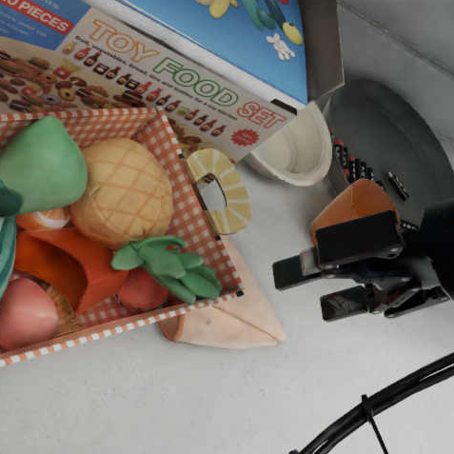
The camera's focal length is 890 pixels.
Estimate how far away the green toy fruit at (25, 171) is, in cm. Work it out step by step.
Physical size ≈ 5.7 cm
Opposite edges: (8, 143), (50, 209)
Apparent size = sqrt((50 - 8)^2 + (209 - 143)^2) = 78 px
Distance = focal length * physical size / apparent size = 890 * 5.7 / 78 = 65.0 cm
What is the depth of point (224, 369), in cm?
83.6
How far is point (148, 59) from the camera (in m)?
0.732
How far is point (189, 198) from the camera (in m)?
0.769
